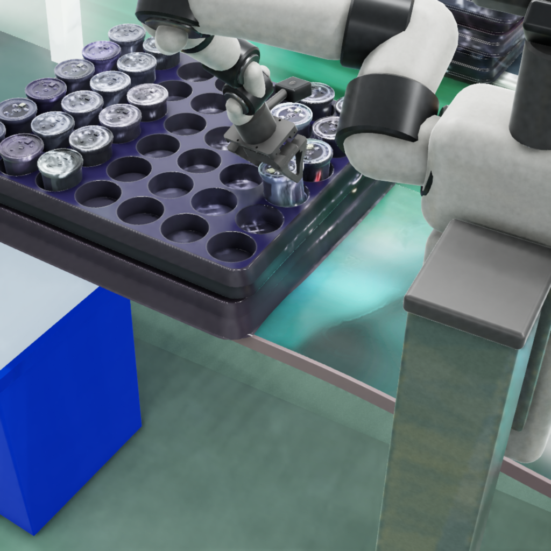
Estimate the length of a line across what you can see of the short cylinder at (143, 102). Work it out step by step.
Actual size ≈ 6.5 cm
Edges: (129, 102), (166, 102)
Size in the image = 166 - 129 = 37 px
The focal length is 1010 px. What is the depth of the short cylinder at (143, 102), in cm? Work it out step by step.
Depth = focal length · actual size / size in the image = 1010 · 6.5 / 37 = 177.4 cm
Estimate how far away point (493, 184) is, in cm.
94.3
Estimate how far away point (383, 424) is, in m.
2.360
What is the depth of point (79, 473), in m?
2.185
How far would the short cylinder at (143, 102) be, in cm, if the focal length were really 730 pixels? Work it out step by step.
Depth = focal length · actual size / size in the image = 730 · 6.5 / 37 = 128.2 cm
